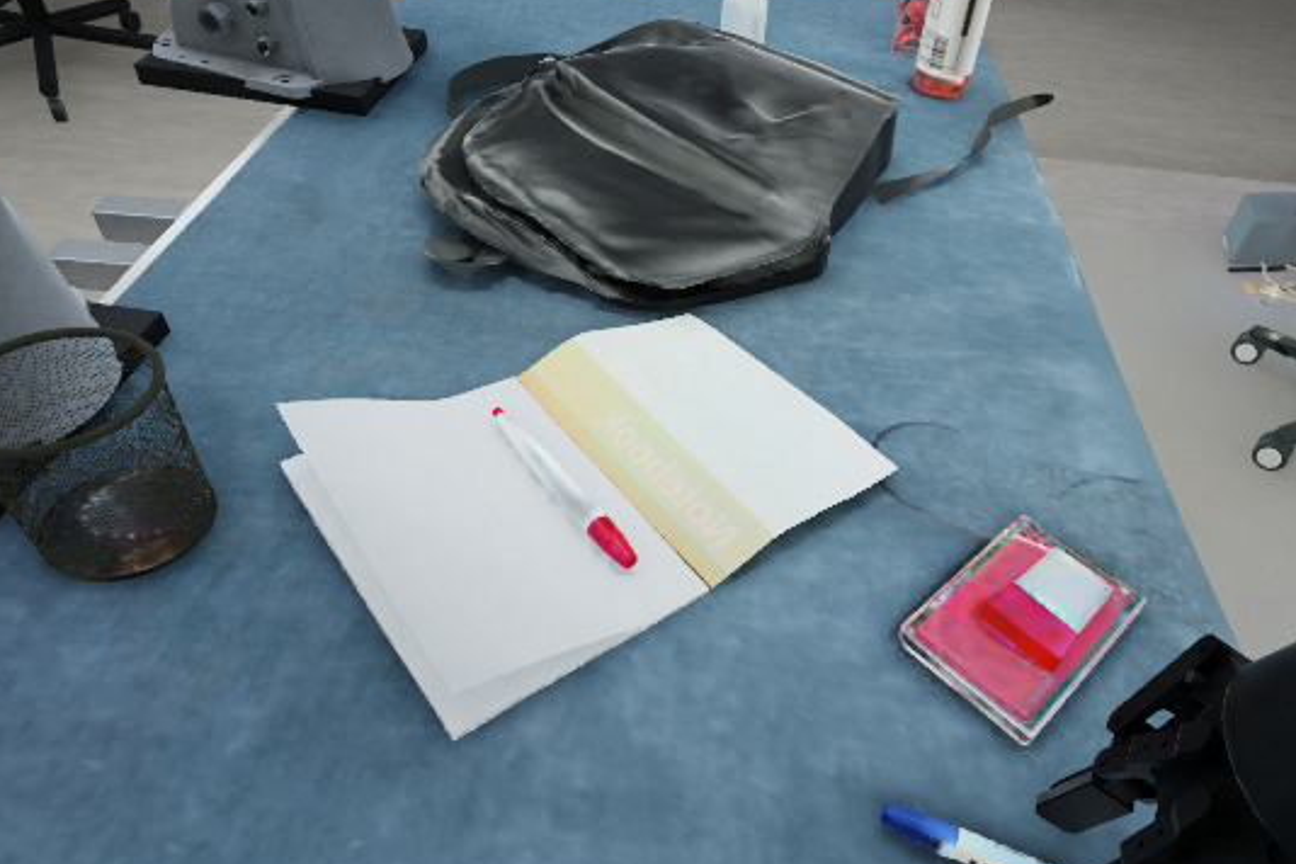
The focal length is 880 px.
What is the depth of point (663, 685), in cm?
43.3
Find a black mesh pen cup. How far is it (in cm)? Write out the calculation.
Pixel: (132, 535)
Edges: (24, 335), (119, 579)
Size in pixels = sqrt((119 - 24)**2 + (579 - 335)**2) = 262 px
Physical size ~ 12.4 cm
Distance from the camera = focal length * physical size / size in pixels = 880 * 12.4 / 262 = 41.6 cm
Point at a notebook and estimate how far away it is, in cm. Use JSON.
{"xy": [491, 581], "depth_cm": 43.6}
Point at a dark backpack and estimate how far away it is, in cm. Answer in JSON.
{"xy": [593, 144], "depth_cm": 72.2}
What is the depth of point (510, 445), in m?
0.530
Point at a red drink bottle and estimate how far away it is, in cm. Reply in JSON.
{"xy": [962, 30], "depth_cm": 93.6}
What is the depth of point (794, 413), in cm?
56.8
